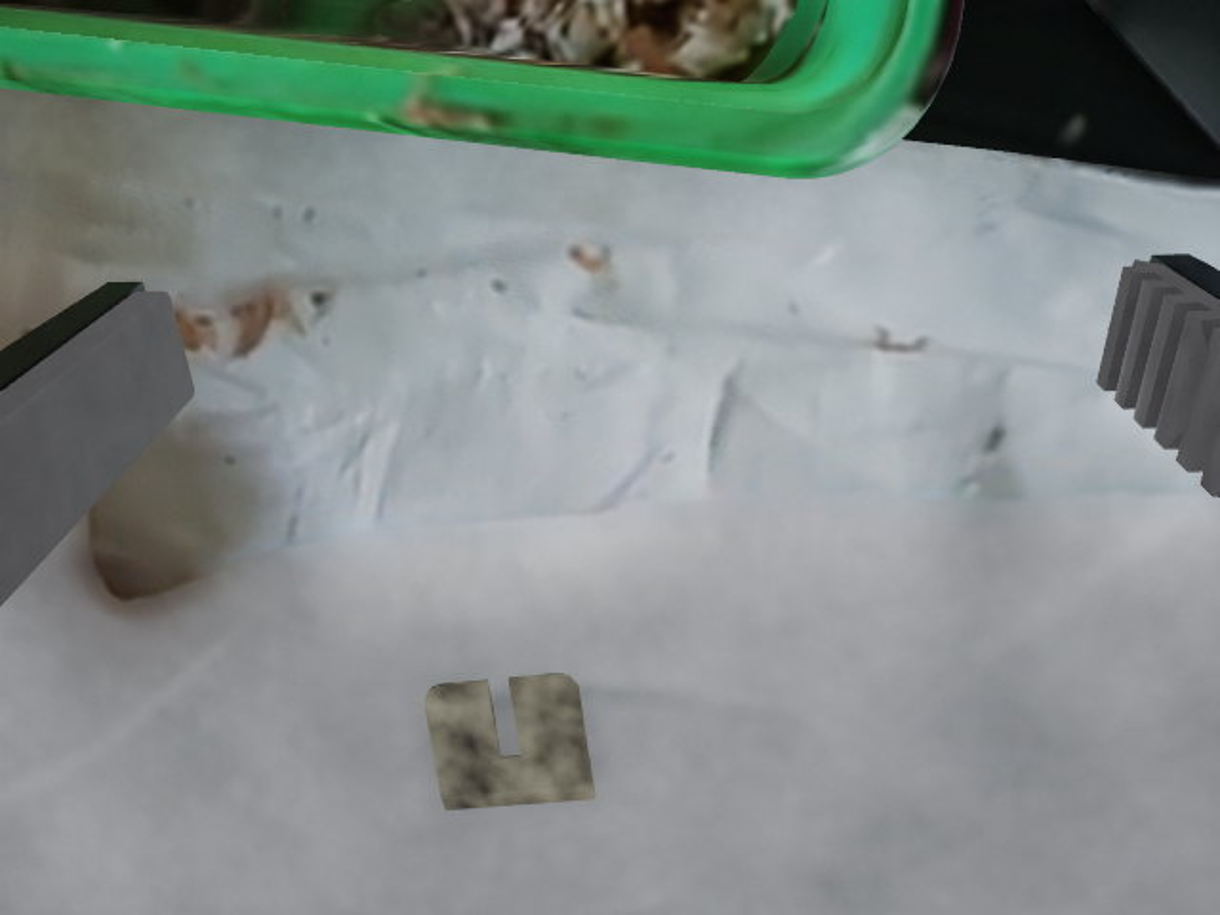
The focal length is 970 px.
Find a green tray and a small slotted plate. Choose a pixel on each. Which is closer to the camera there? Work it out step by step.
Green tray: at (830, 54), depth ~ 21.4 cm
Small slotted plate: at (448, 710), depth ~ 27.0 cm
Compare the depths: 21.4 < 27.0
Closer: green tray
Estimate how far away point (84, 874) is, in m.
0.296
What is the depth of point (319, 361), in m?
0.259
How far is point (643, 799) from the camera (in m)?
0.271
